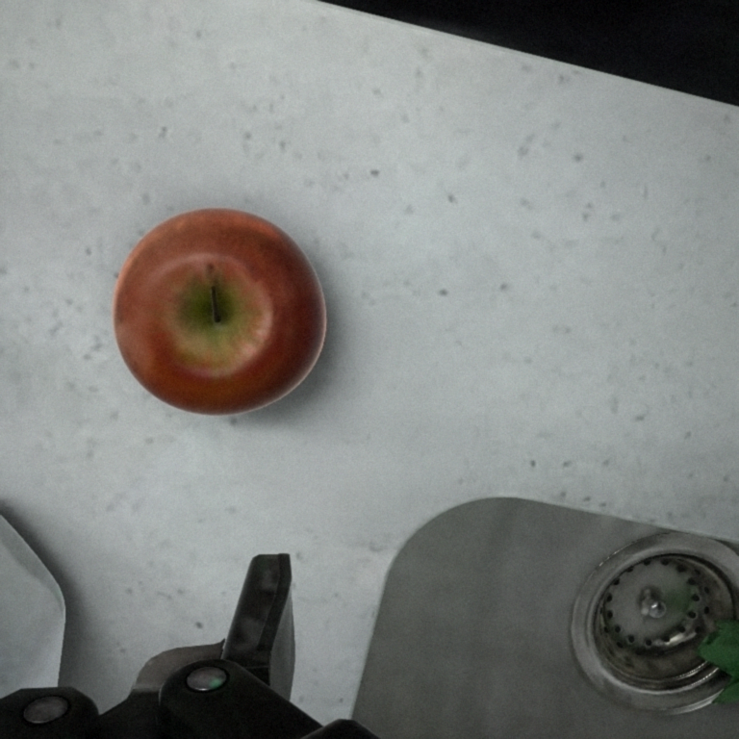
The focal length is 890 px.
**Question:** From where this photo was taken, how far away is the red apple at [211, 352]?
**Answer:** about 259 mm

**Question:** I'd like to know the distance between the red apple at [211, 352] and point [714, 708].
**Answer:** about 416 mm

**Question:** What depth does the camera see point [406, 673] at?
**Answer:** about 510 mm

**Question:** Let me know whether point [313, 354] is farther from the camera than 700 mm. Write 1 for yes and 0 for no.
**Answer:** 0

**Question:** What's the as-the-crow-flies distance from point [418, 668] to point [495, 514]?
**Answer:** about 103 mm

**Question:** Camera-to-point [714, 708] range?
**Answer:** about 522 mm

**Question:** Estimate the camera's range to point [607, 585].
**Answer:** about 505 mm

